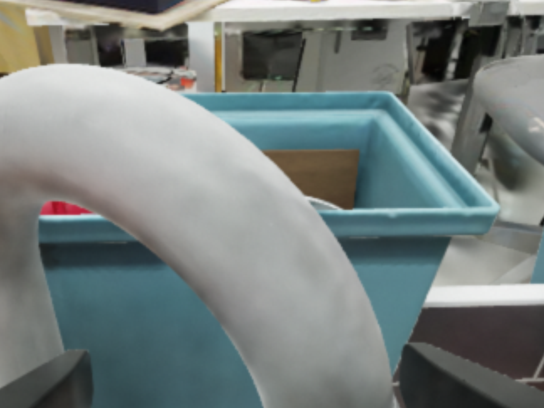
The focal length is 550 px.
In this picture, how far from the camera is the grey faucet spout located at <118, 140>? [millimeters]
67 mm
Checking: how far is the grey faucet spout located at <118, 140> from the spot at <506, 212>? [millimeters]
1755 mm
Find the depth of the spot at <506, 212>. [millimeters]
1677 mm
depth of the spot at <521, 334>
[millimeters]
239 mm
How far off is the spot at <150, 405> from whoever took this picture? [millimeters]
189 mm
